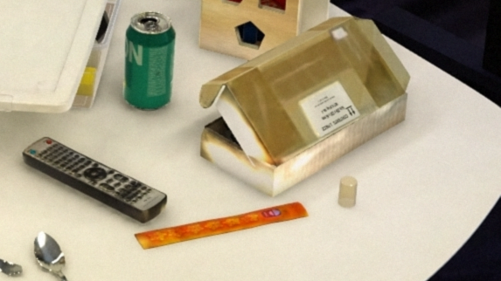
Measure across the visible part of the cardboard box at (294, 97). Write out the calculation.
Physical span ≈ 16.4 cm
Opposite edges: (267, 50), (332, 162)
Span in pixels = √((332 - 267)² + (162 - 50)²) = 129 px
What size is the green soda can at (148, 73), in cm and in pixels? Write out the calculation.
Physical span ≈ 13.0 cm
Opposite edges: (147, 110), (151, 11)
Span in pixels = √((151 - 147)² + (110 - 11)²) = 99 px
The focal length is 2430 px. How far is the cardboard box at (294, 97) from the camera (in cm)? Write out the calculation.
Depth = focal length × physical span / span in pixels = 2430 × 16.4 / 129 = 308.9 cm
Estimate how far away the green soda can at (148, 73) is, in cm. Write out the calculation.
Depth = focal length × physical span / span in pixels = 2430 × 13.0 / 99 = 319.1 cm
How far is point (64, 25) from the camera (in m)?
3.133
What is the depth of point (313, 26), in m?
3.316
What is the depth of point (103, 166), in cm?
303.8
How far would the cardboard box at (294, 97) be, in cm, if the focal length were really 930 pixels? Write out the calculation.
Depth = focal length × physical span / span in pixels = 930 × 16.4 / 129 = 118.2 cm
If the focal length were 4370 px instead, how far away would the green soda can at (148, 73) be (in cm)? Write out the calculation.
Depth = focal length × physical span / span in pixels = 4370 × 13.0 / 99 = 573.8 cm
